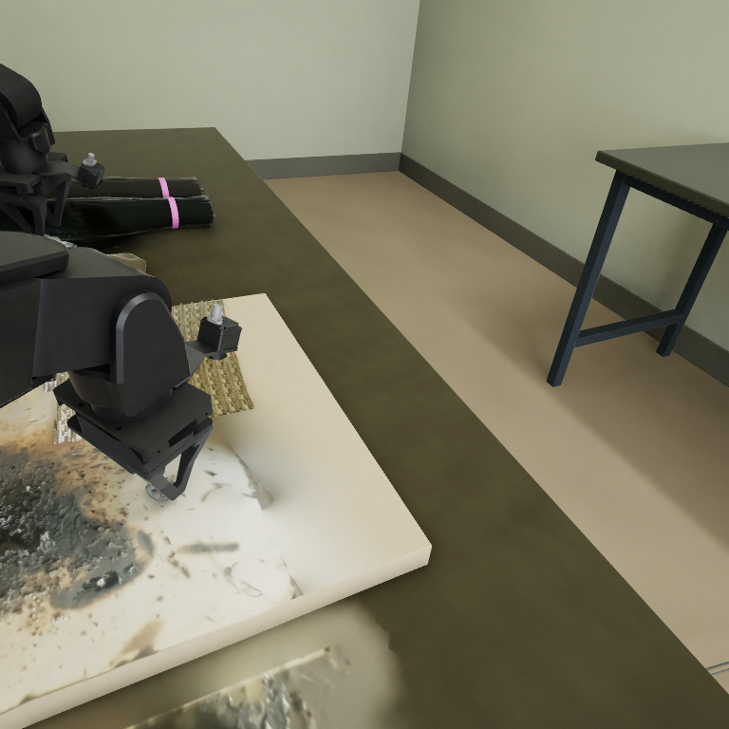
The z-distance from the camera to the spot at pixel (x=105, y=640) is 40 centimeters.
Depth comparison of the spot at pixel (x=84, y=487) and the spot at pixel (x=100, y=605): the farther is the spot at pixel (x=84, y=487).
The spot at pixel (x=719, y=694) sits 44 centimeters from the camera.
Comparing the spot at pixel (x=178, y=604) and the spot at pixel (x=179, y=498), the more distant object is the spot at pixel (x=179, y=498).
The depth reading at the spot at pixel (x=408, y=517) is 51 centimeters.
